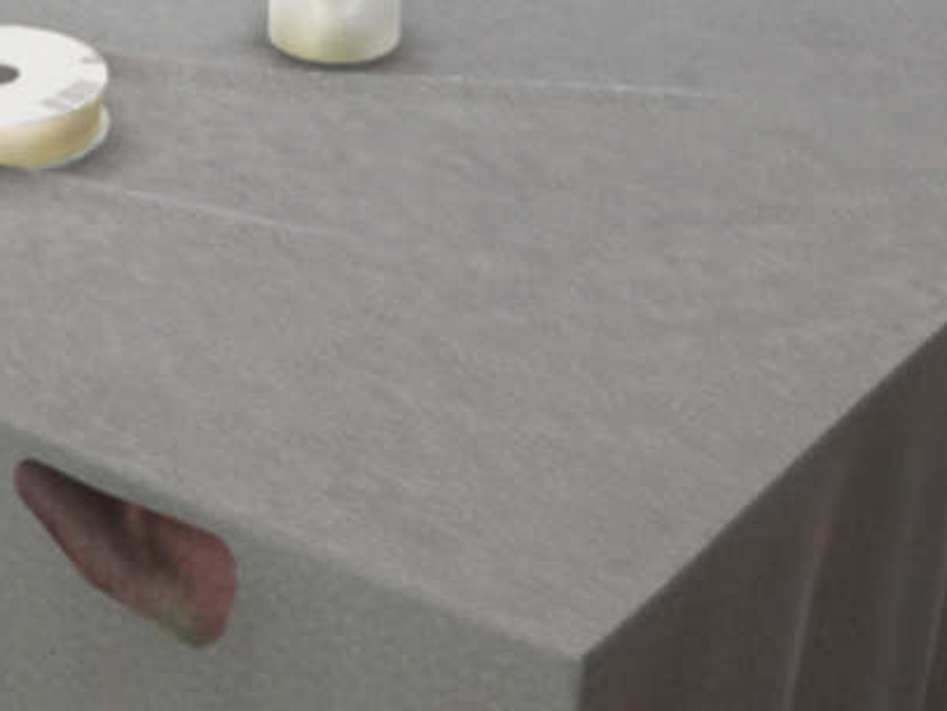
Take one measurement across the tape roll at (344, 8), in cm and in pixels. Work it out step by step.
Actual span ~ 4.9 cm
Edges: (269, 2), (399, 2)
Span in the image = 399 - 269 = 130 px
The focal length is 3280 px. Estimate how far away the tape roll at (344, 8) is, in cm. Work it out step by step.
Distance from the camera = focal length * actual span / span in the image = 3280 * 4.9 / 130 = 123.6 cm
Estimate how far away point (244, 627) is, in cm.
98.0
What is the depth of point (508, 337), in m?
1.059
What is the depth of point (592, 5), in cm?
129.1
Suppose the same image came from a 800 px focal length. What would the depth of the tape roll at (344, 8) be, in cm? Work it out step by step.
Distance from the camera = focal length * actual span / span in the image = 800 * 4.9 / 130 = 30.2 cm
